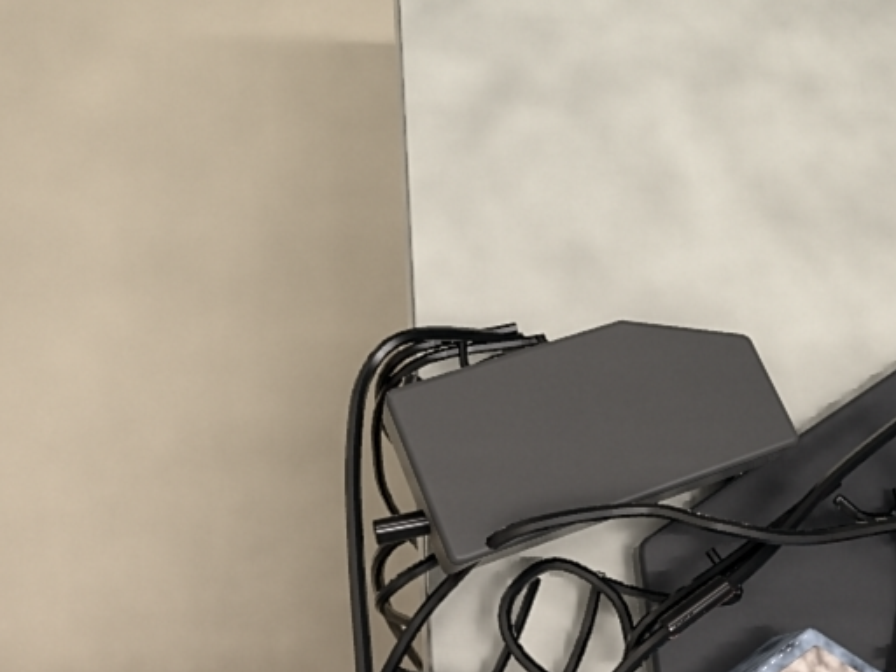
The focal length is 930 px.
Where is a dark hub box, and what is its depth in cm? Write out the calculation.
Pixel: (679, 427)
Edges: (409, 487), (760, 361)
Apparent size = sqrt((760 - 409)^2 + (487 - 361)^2) = 373 px
Physical size ≈ 14.7 cm
Depth = focal length * physical size / apparent size = 930 * 14.7 / 373 = 36.7 cm
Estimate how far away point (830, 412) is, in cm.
41.2
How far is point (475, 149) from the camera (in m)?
0.430
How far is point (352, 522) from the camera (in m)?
0.328
